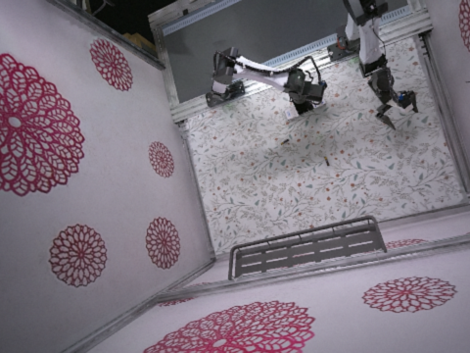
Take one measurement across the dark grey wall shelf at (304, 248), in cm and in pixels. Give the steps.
True size ≈ 9.9 cm
Edges: (301, 230), (307, 262)
Apparent size = √((307 − 301)² + (262 − 230)²) = 33 px
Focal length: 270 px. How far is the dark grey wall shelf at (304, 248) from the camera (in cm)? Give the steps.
Distance from the camera = focal length × true size / apparent size = 270 × 9.9 / 33 = 81.0 cm
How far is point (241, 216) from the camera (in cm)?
130.7
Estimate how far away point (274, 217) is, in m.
1.26
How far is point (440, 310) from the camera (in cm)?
44.7
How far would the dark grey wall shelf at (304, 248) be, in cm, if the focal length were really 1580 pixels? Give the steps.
Distance from the camera = focal length × true size / apparent size = 1580 × 9.9 / 33 = 474.0 cm
